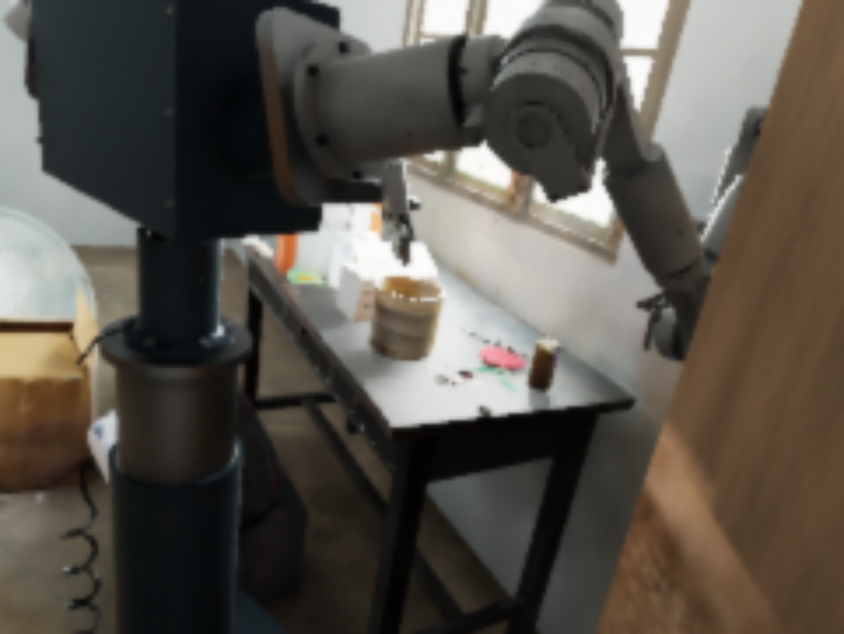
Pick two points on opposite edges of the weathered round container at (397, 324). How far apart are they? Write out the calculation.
True size ≈ 13.1 cm
Opposite edges: (371, 312), (436, 323)
Apparent size = √((436 - 371)² + (323 - 312)²) = 66 px
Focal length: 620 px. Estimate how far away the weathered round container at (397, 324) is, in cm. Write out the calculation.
Distance from the camera = focal length · true size / apparent size = 620 · 13.1 / 66 = 123.1 cm
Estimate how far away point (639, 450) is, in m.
1.38
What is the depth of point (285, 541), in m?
1.55
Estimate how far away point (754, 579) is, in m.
0.55
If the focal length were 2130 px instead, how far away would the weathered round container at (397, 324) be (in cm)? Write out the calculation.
Distance from the camera = focal length · true size / apparent size = 2130 · 13.1 / 66 = 422.8 cm
